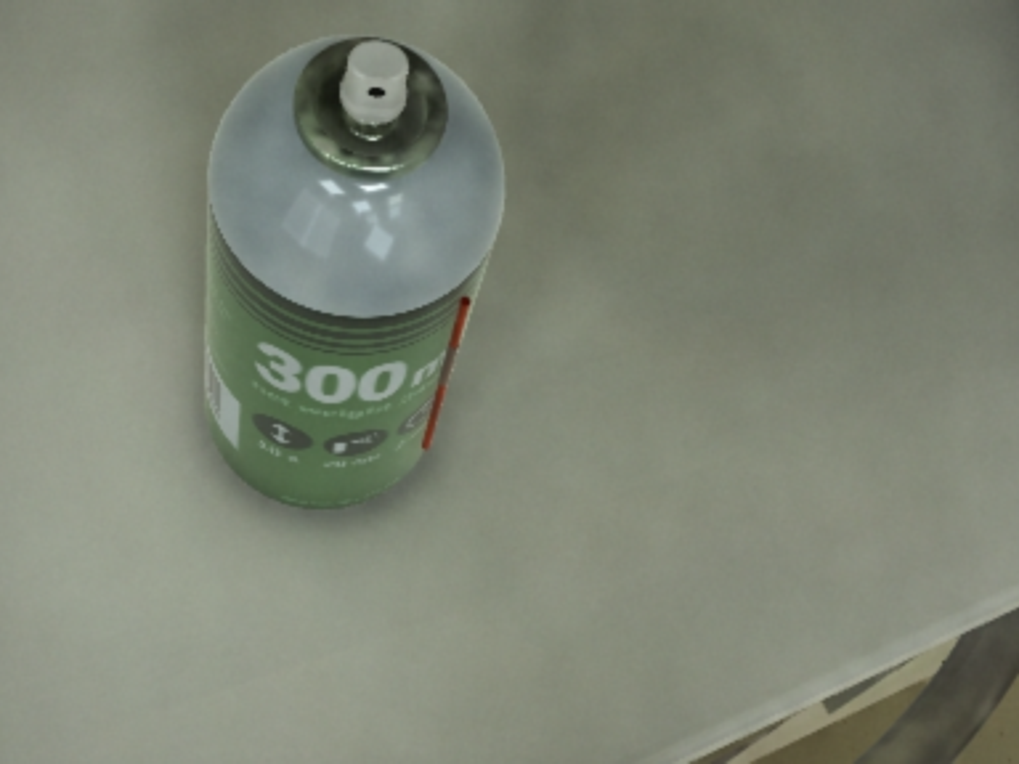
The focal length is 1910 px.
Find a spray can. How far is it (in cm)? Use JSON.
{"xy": [364, 229], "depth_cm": 39.4}
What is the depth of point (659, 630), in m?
0.546
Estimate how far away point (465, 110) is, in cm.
40.7
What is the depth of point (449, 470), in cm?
55.2
